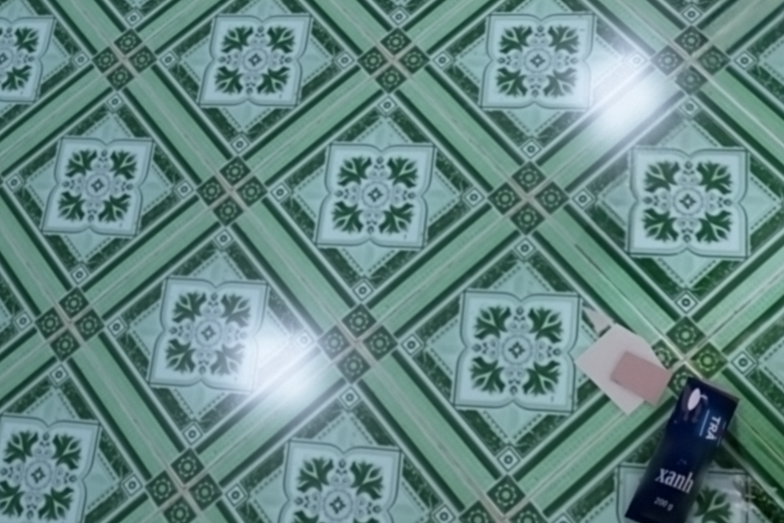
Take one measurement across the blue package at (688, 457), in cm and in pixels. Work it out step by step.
True size ≈ 6.9 cm
Edge pixels: (658, 444), (709, 467)
Size in pixels = sqrt((709 - 658)^2 + (467 - 444)^2) = 56 px
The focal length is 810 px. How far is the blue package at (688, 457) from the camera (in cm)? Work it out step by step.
Depth = focal length * true size / size in pixels = 810 * 6.9 / 56 = 99.8 cm
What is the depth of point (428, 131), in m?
1.20
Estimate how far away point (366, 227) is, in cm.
116.7
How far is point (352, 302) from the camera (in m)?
1.14
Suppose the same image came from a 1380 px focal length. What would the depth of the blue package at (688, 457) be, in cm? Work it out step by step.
Depth = focal length * true size / size in pixels = 1380 * 6.9 / 56 = 170.0 cm
